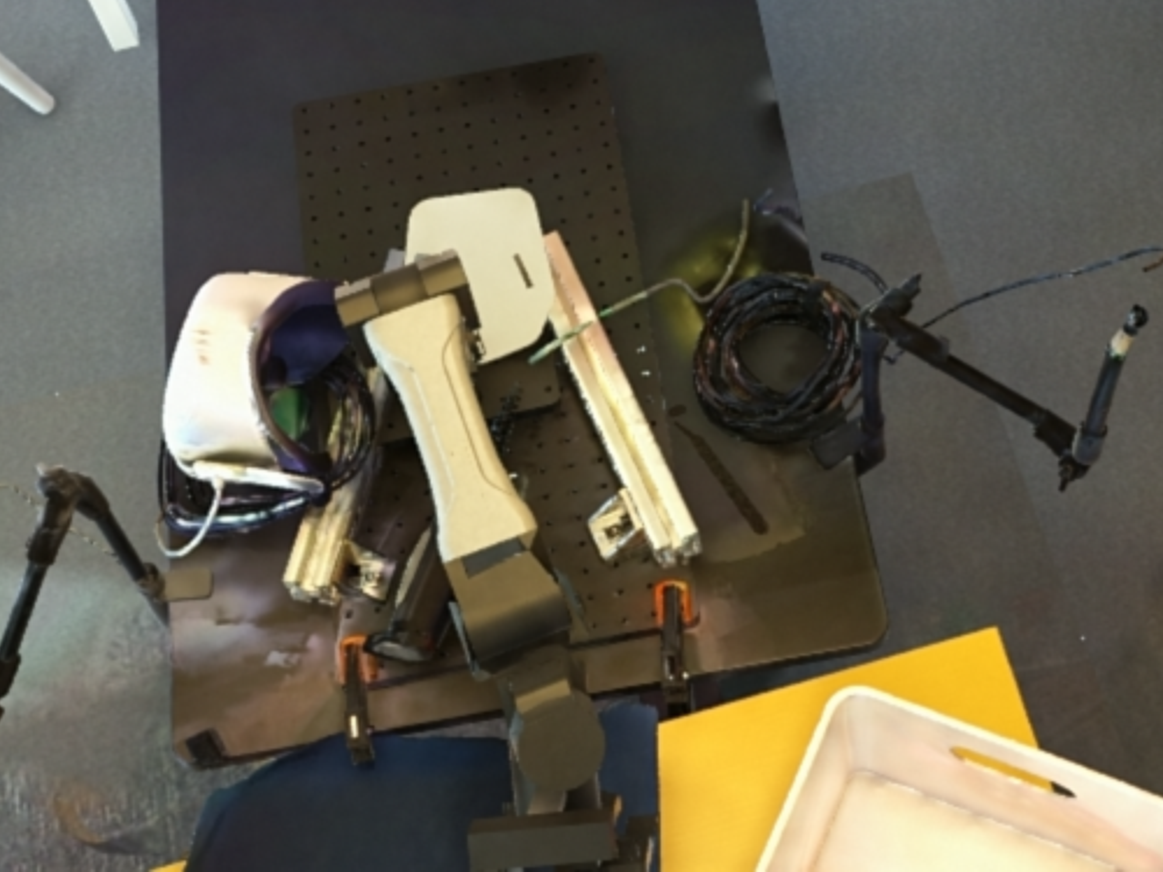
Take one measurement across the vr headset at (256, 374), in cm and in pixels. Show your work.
Real span ~ 18.1 cm
Edges: (245, 483), (268, 274)
Span in the image = sqrt((268 - 245)**2 + (483 - 274)**2) = 210 px
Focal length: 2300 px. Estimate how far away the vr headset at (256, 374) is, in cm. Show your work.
Depth = focal length * real span / span in the image = 2300 * 18.1 / 210 = 198.2 cm
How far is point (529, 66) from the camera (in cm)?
224.9
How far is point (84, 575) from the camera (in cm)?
278.4
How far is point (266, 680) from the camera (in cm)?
192.9
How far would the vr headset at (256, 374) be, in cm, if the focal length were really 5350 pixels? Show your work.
Depth = focal length * real span / span in the image = 5350 * 18.1 / 210 = 461.1 cm
